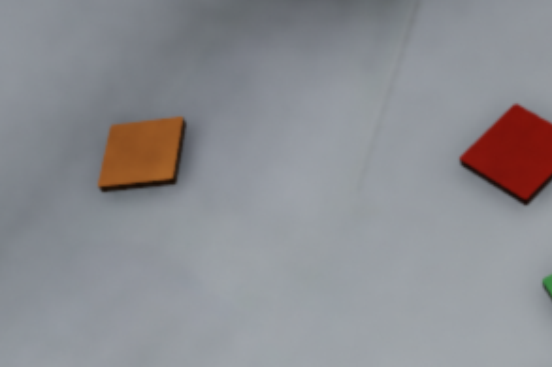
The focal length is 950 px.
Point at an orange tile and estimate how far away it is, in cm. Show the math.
Position in the image: (127, 160)
Edge pixels: (103, 158), (182, 150)
Span in pixels = √((182 - 103)² + (158 - 150)²) = 79 px
Actual span ≈ 2.6 cm
Depth = focal length × actual span / span in pixels = 950 × 2.6 / 79 = 31.3 cm
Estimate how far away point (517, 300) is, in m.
0.25
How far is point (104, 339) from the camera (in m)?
0.27
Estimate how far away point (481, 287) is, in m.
0.25
